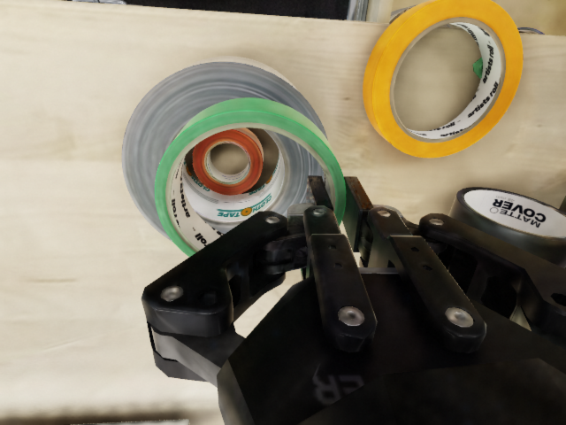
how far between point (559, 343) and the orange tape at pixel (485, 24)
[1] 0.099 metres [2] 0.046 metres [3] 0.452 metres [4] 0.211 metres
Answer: 4
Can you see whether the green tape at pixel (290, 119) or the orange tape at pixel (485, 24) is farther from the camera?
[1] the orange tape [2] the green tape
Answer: 1
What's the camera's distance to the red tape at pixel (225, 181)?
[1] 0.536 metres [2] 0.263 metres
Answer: 2
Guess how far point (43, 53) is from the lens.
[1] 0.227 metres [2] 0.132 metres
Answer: 1
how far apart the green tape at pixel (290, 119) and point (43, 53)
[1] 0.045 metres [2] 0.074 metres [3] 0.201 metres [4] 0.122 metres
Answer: 3
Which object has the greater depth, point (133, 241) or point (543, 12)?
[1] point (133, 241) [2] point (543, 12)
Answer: 2
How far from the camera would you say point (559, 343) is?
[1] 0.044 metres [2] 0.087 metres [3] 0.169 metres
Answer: 2
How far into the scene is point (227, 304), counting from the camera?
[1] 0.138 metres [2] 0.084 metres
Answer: 2
